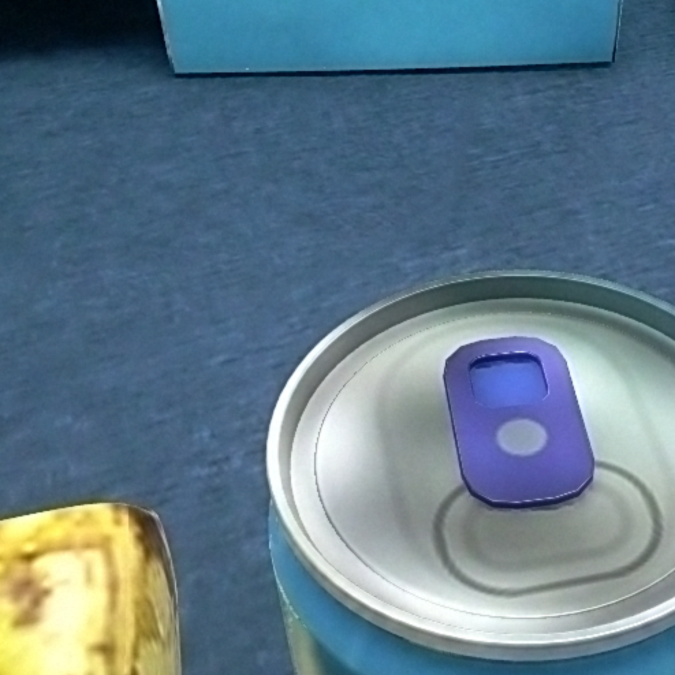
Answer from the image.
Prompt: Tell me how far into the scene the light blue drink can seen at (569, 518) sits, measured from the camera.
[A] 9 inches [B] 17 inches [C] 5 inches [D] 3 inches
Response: C

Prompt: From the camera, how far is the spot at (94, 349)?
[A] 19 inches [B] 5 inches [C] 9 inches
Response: A

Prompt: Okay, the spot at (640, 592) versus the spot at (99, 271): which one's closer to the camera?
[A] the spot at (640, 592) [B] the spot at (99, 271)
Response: A

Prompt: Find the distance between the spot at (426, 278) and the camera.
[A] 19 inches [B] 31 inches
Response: A

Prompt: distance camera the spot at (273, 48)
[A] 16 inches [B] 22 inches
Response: B

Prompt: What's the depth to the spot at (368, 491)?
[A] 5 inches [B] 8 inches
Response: A

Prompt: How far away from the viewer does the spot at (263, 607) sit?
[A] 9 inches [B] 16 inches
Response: B

